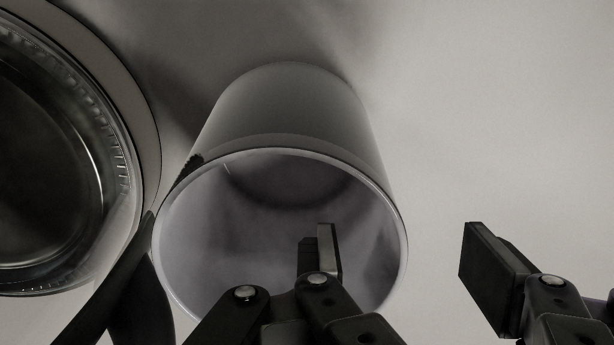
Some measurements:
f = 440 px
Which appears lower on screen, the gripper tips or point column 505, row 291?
point column 505, row 291
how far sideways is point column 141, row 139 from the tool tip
11.2 cm left
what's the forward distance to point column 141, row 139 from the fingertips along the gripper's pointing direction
5.5 cm
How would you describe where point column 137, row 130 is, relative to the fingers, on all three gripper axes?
11.2 cm left, 3.3 cm up, 5.4 cm forward
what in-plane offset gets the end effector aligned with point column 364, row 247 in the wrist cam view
0.8 cm left, 1.3 cm down
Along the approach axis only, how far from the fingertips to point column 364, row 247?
2.6 cm
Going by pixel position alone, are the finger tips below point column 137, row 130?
yes
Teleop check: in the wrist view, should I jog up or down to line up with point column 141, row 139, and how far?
2.9 cm up
